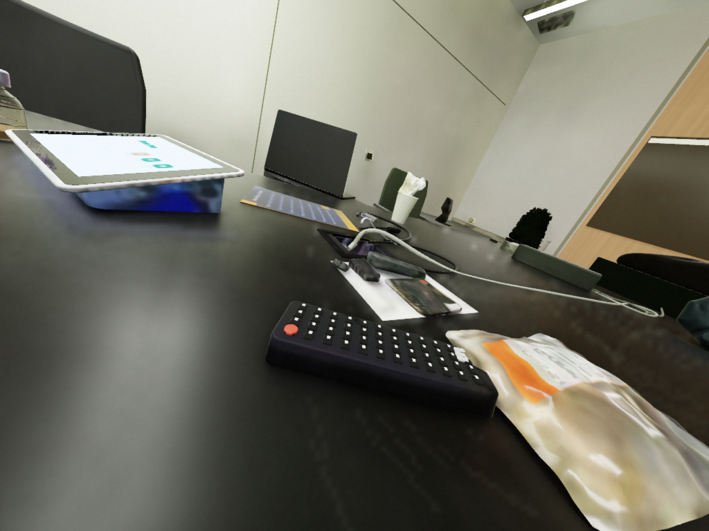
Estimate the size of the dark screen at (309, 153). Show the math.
True size ≈ 38.2 cm
Opposite edges: (270, 142), (350, 166)
Apparent size = √((350 − 270)² + (166 − 142)²) = 84 px
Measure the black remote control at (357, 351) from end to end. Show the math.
True size ≈ 16.8 cm
Opposite edges: (272, 330), (494, 385)
Apparent size = √((494 − 272)² + (385 − 330)²) = 229 px
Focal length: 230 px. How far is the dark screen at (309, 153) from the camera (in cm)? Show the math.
Distance from the camera = focal length × true size / apparent size = 230 × 38.2 / 84 = 104.6 cm
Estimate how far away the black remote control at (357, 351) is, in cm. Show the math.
Distance from the camera = focal length × true size / apparent size = 230 × 16.8 / 229 = 16.9 cm
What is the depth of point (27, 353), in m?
0.109
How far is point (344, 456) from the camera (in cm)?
11.4
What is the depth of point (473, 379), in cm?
17.2
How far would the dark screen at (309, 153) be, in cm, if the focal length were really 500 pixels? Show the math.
Distance from the camera = focal length × true size / apparent size = 500 × 38.2 / 84 = 227.4 cm
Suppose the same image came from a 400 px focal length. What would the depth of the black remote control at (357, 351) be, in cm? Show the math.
Distance from the camera = focal length × true size / apparent size = 400 × 16.8 / 229 = 29.3 cm
